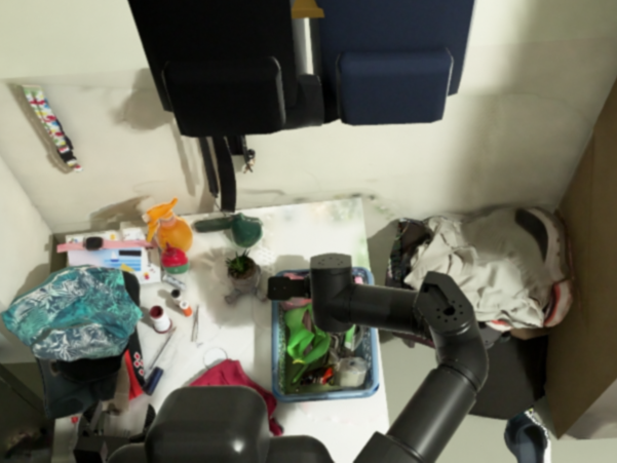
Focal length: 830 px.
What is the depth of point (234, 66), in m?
1.246
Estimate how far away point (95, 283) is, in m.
1.755
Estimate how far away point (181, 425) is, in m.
1.057
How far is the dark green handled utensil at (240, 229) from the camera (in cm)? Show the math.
Physical span ~ 14.2 cm
Edge pixels: (204, 219), (262, 236)
Span in the image = sqrt((262 - 204)**2 + (236 - 219)**2) = 60 px
Distance = focal length * physical span / span in the image = 830 * 14.2 / 60 = 196.4 cm
